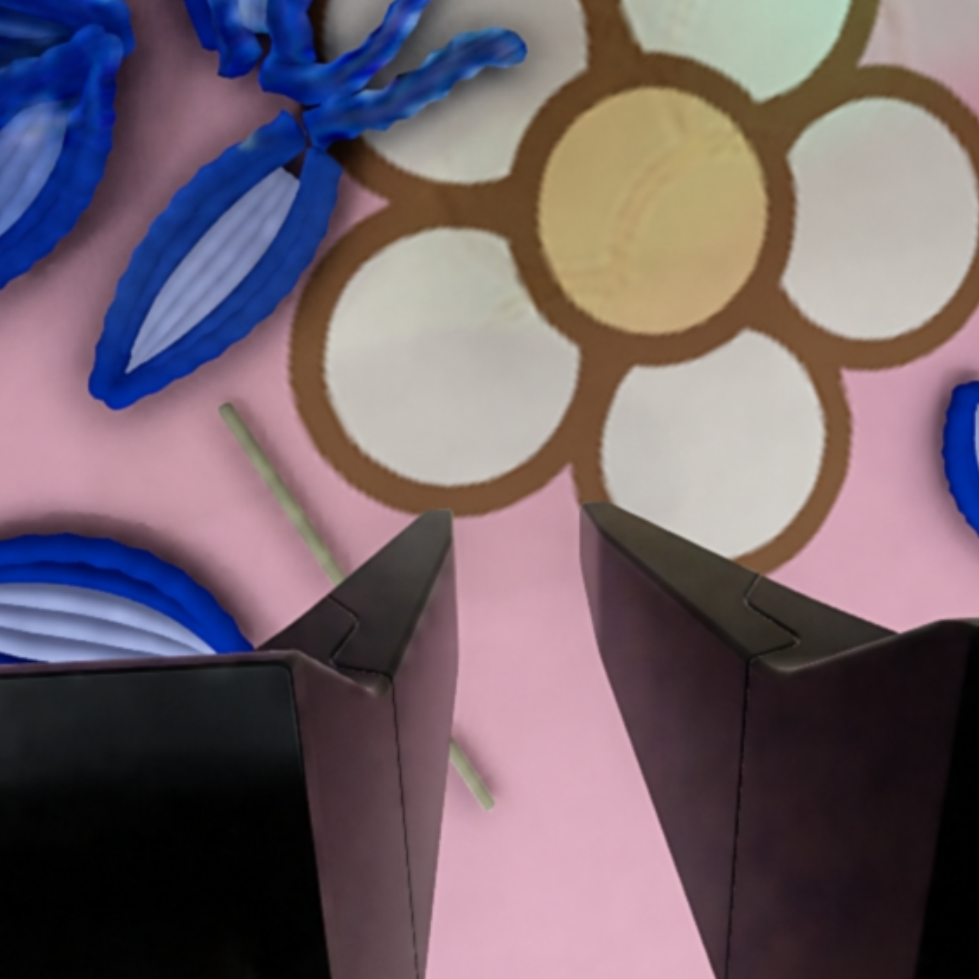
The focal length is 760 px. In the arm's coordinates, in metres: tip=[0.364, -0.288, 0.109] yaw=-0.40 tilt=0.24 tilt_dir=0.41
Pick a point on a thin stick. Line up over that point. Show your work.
Thin stick: at (289, 509)
Going straight down, the gripper lands at: (447, 459)
Offset right in the picture ≈ -0.036 m
Offset up in the picture ≈ -0.008 m
Picture right, in the arm's axes = (cos(yaw), sin(yaw)) = (cos(-0.40), sin(-0.40)) = (0.921, -0.389)
Picture up, in the arm's axes = (-sin(yaw), cos(yaw)) = (0.389, 0.921)
Move = offset right · picture right + offset up · picture up = -0.036 · (0.921, -0.389) + (-0.008) · (0.389, 0.921) = (-0.036, 0.007) m
New position = tip + move = (0.364, -0.288) + (-0.036, 0.007) = (0.328, -0.281) m
Distance to move = √((-0.036)² + 0.007²) = 0.037 m
Already lined up (within 0.02 m)? 0.037 ≥ 0.02, so no
